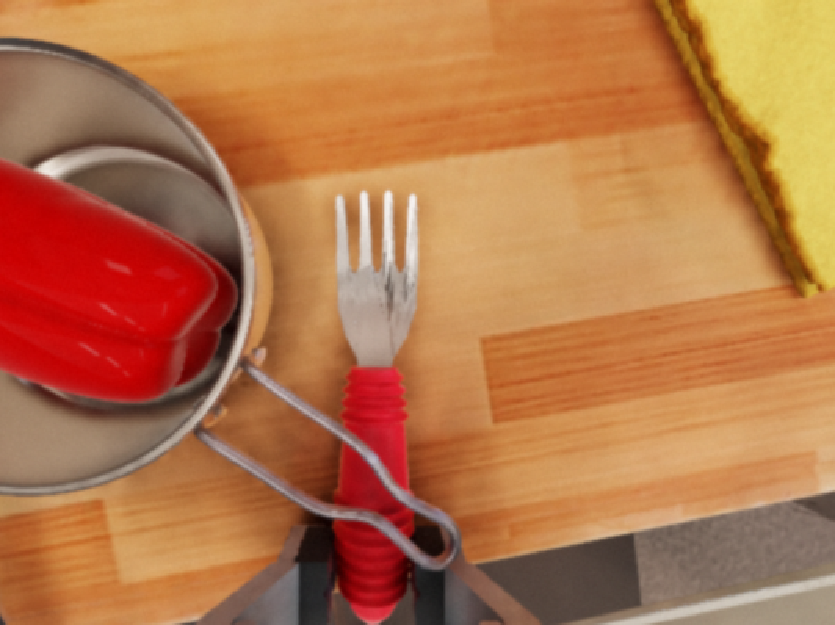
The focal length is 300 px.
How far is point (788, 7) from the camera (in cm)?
9.4
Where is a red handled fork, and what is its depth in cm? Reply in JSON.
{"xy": [375, 343], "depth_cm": 9.5}
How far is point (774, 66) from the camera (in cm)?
9.4
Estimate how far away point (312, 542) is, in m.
0.089
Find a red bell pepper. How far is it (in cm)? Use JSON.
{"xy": [115, 318], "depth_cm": 5.8}
